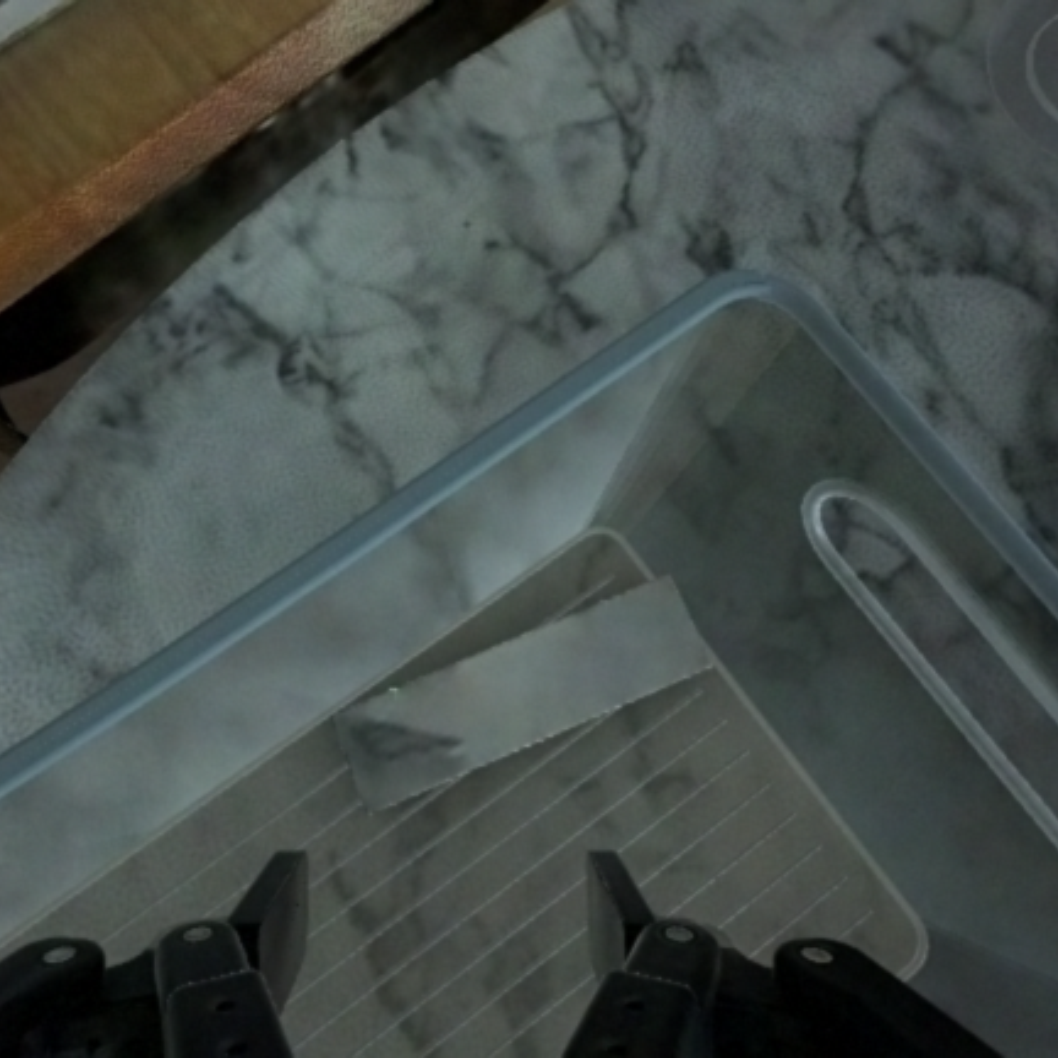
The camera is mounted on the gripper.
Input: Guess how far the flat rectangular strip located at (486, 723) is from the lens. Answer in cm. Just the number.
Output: 18.9
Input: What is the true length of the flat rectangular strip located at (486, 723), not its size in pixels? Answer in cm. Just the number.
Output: 9.6
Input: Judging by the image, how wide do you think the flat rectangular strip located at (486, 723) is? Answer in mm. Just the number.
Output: 27
